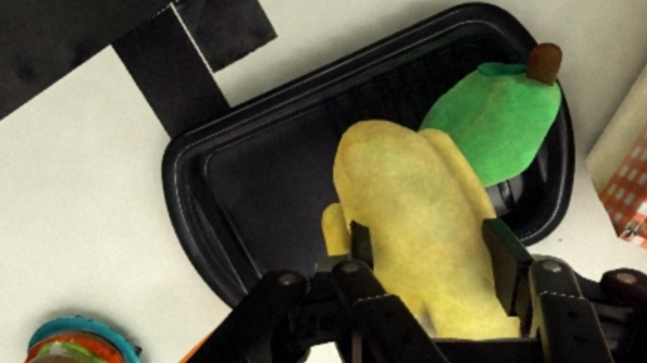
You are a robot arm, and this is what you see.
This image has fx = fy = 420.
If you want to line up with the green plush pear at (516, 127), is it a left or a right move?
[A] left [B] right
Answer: [B] right
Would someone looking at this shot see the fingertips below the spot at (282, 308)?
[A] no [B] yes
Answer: [A] no
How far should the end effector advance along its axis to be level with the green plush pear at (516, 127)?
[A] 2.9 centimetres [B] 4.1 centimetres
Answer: [B] 4.1 centimetres
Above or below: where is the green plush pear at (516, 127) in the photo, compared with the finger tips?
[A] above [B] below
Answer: [A] above
